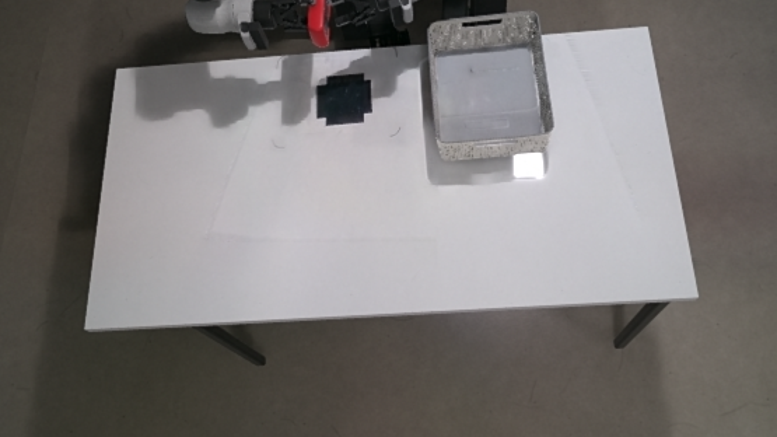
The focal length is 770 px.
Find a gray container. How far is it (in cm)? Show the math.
Position in the image: (508, 84)
Opposite edges: (482, 15), (497, 156)
Size in pixels = √((497 - 482)² + (156 - 15)²) = 142 px
Physical size ≈ 38.5 cm
Depth = focal length · physical size / size in pixels = 770 · 38.5 / 142 = 208.8 cm
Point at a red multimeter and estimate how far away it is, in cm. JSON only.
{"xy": [318, 17], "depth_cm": 188.0}
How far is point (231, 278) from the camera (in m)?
1.97
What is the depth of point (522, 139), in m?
1.91
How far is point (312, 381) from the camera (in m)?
2.59
